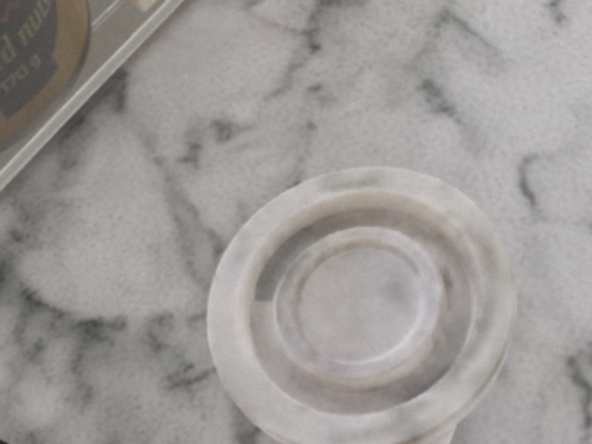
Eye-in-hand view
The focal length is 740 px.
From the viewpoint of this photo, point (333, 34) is 0.210 metres away.
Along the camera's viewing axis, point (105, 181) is 0.196 metres out.
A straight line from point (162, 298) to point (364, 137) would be 0.065 metres long.
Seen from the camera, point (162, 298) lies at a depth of 0.179 metres.
